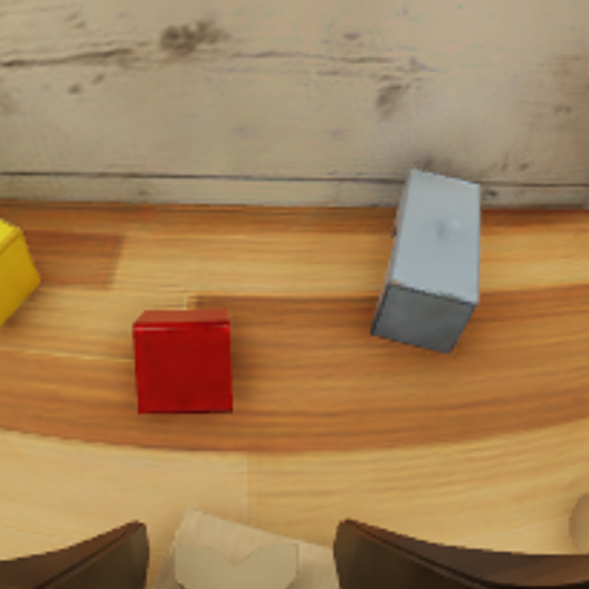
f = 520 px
Guess how far the point at (538, 449) is from the lens.
about 154 millimetres

Compared with the bridge block at (418, 288), is the point at (268, 300) closer to the camera? Write 1 for yes and 0 for no.
0

From where this photo was taken, how far away is the red triangular roof block at (202, 383)?
about 152 millimetres

is the point at (458, 481) behind the point at (349, 334) depth-wise
Write 1 for yes and 0 for no.
0

Can you tell how far the point at (412, 280) is from the camera?
about 157 millimetres

How far from the camera would you say the point at (426, 397) is?
about 165 millimetres

For this image, determine the depth of the point at (24, 334).
about 164 millimetres

